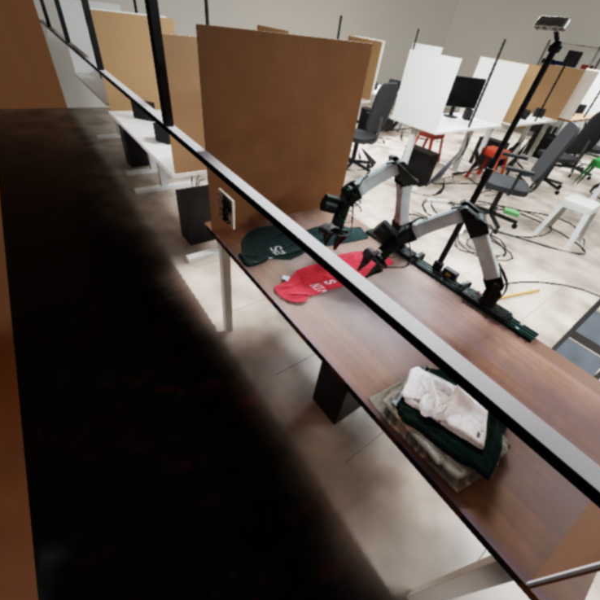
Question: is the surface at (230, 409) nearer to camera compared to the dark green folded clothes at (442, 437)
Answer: no

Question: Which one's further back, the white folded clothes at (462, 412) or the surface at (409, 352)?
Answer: the surface at (409, 352)

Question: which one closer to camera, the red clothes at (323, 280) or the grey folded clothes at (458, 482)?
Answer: the grey folded clothes

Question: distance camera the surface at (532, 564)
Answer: around 2.3 feet

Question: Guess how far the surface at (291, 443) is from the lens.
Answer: around 5.3 feet

